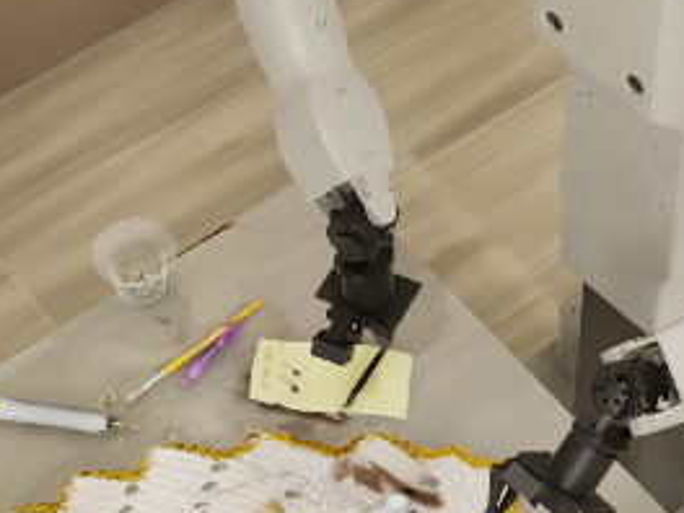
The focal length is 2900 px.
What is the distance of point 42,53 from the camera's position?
4686 millimetres

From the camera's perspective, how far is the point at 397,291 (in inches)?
128.30

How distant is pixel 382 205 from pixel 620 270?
1.330 feet

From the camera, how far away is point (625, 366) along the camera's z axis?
298.4 cm

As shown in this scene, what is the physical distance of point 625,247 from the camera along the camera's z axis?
11.061ft

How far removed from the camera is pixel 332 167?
3127mm

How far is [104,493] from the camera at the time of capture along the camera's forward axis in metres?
3.273

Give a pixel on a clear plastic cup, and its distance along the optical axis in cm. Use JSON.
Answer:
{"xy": [120, 247], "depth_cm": 343.6}

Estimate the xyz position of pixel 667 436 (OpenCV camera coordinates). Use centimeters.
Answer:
(41.6, 23.0, 372.9)

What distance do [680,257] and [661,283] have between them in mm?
55

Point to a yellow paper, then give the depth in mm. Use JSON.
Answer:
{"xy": [389, 392], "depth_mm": 3352}

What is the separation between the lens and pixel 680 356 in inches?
117.26

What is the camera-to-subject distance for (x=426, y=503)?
3.259 m

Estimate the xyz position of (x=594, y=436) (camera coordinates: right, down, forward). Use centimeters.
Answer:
(25.9, 18.5, 298.7)

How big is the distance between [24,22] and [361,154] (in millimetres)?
1579
